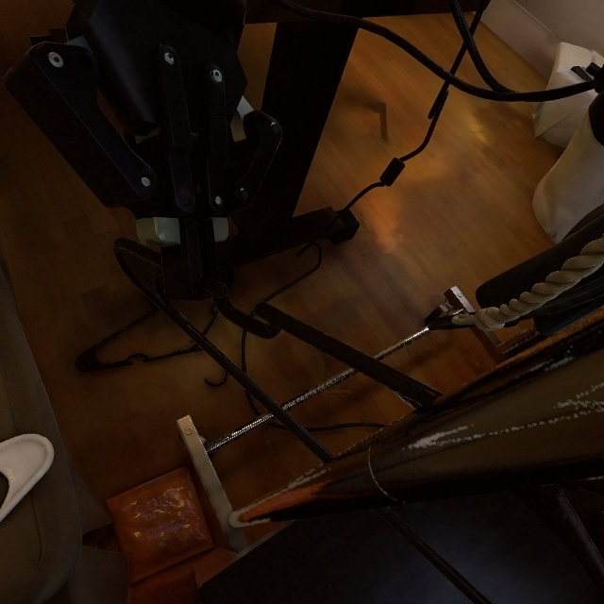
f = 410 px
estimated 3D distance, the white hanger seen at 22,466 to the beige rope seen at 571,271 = 434 mm
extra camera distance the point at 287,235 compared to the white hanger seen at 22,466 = 646 mm
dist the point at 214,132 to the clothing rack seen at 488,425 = 168 mm
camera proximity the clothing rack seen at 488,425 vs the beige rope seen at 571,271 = the clothing rack
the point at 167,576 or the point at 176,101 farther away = the point at 167,576
